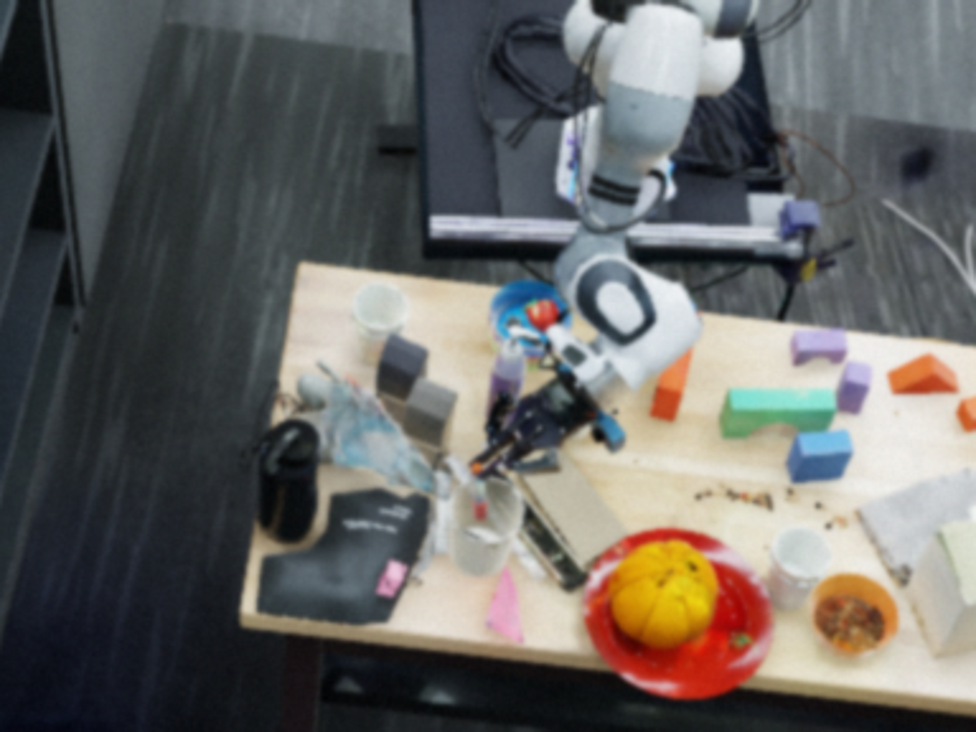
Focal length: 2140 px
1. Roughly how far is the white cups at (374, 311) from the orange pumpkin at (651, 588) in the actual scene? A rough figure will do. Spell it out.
two feet
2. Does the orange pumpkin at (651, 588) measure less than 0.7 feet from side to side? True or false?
true
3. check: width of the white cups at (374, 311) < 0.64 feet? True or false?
true
